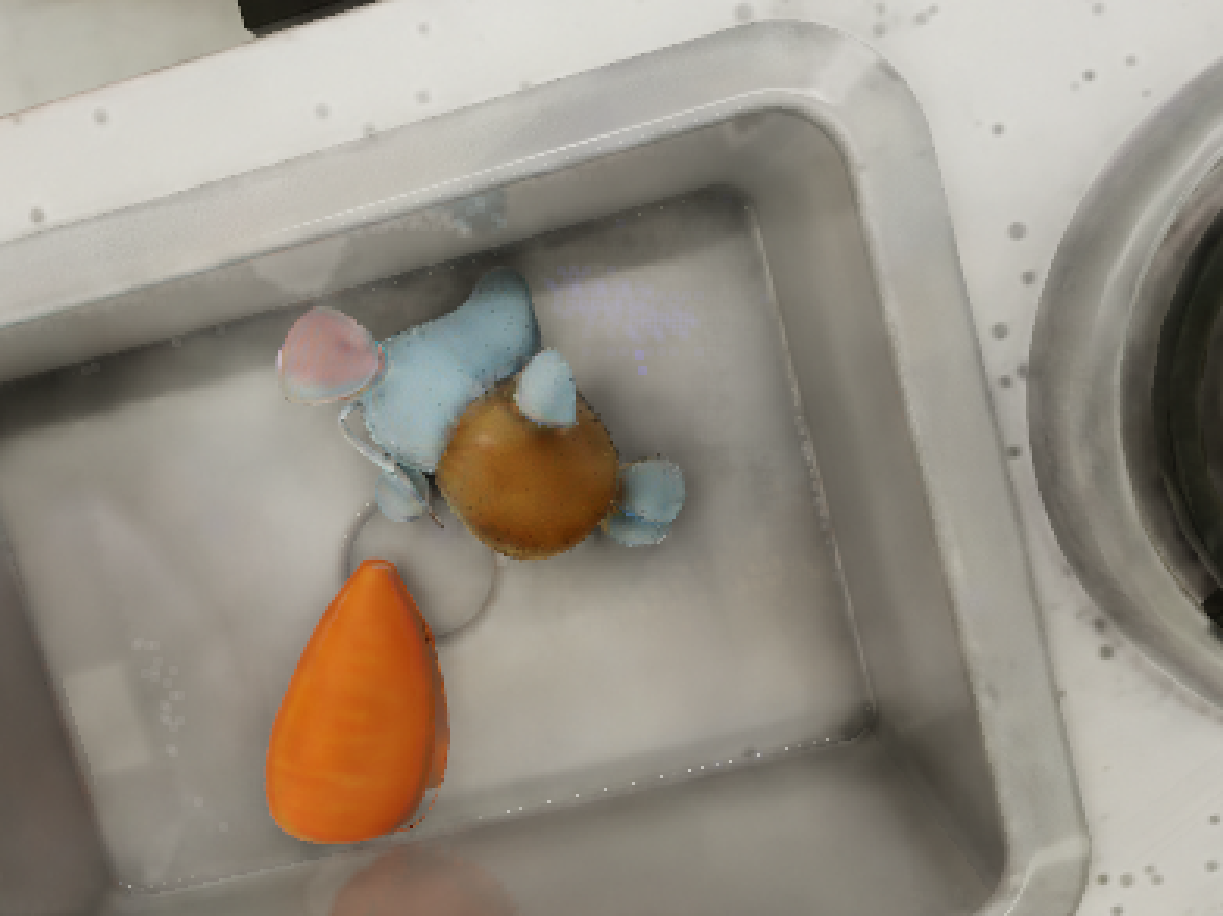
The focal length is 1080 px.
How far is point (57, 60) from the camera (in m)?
0.768
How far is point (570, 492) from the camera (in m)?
0.237
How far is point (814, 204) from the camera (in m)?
0.214
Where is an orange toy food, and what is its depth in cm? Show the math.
Pixel: (361, 723)
Edge pixels: (358, 565), (358, 840)
Apparent size = 840 - 565 = 275 px
Actual size ≈ 6.8 cm
Depth = focal length · actual size / apparent size = 1080 · 6.8 / 275 = 26.7 cm
